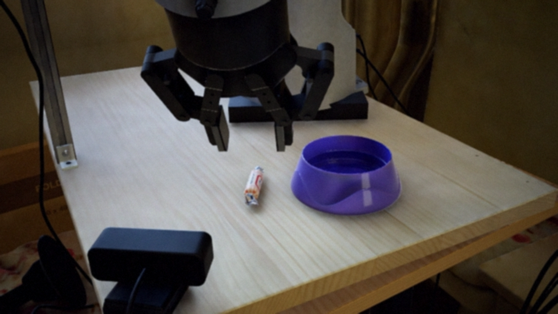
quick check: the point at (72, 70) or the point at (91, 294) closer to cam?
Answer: the point at (91, 294)
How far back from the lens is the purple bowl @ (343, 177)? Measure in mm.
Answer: 461 mm
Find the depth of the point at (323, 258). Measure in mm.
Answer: 414 mm
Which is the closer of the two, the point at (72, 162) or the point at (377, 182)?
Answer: the point at (377, 182)
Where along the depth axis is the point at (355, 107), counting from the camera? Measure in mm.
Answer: 651 mm
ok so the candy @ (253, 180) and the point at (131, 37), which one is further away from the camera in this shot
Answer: the point at (131, 37)
